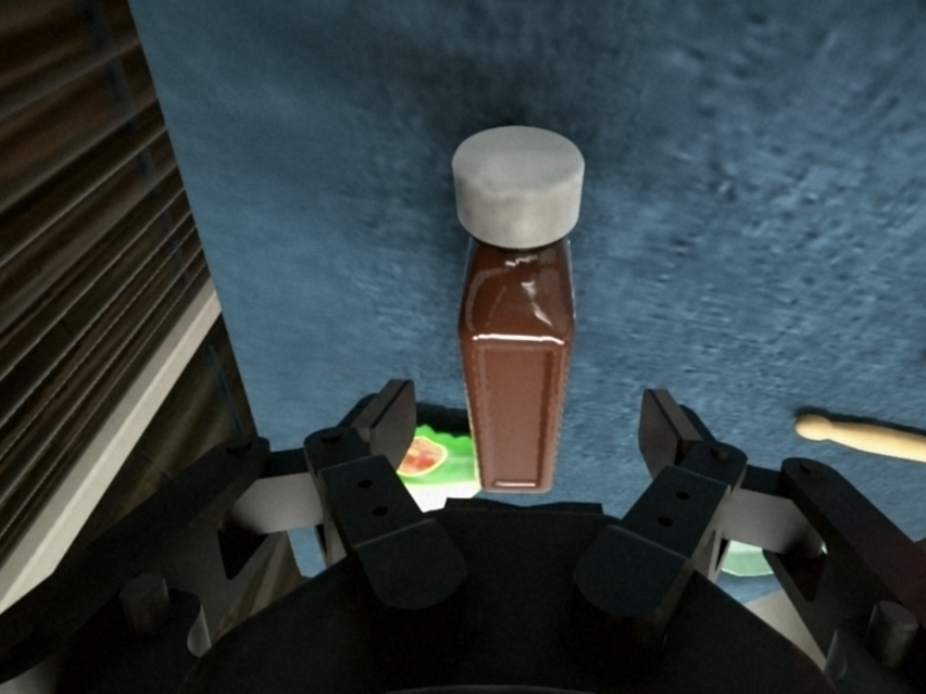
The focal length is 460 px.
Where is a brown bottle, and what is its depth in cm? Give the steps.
Location: (512, 288)
Edges: (460, 362), (570, 362)
Size in pixels = 570 - 460 = 110 px
Physical size ~ 3.6 cm
Depth = focal length * physical size / size in pixels = 460 * 3.6 / 110 = 15.1 cm
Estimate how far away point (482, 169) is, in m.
0.120
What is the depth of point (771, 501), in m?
0.101
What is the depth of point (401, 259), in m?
0.193
